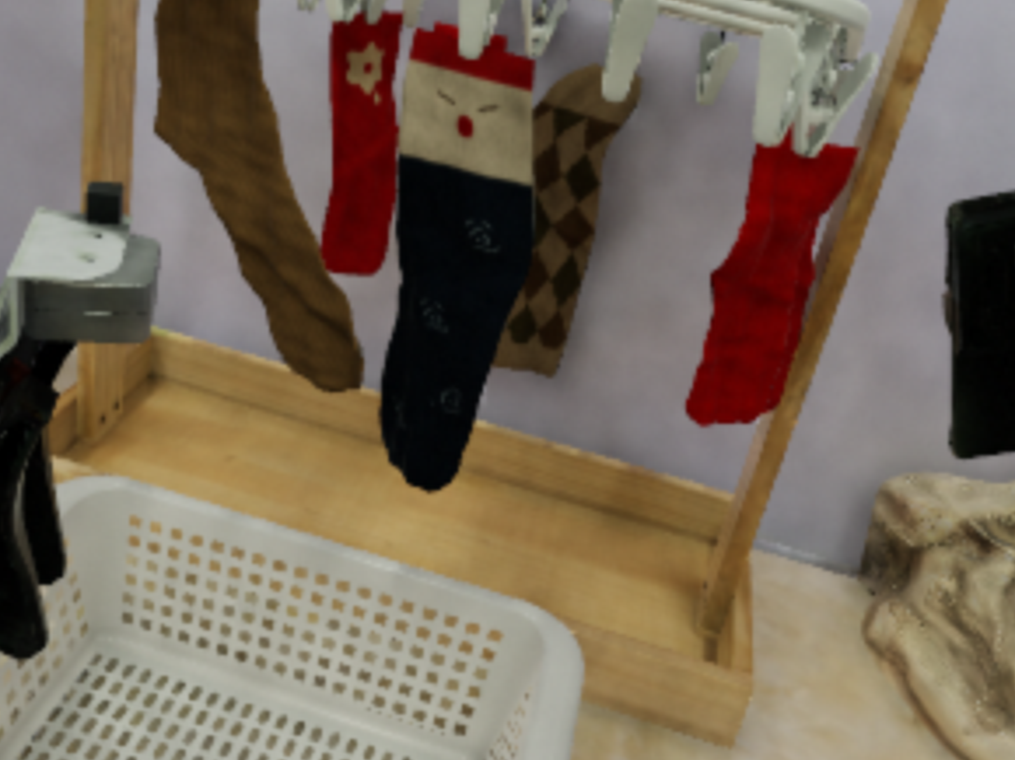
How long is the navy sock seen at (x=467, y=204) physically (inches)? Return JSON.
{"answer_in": 8.6}
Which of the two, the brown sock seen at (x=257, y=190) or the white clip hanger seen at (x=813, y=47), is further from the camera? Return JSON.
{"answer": "brown sock"}
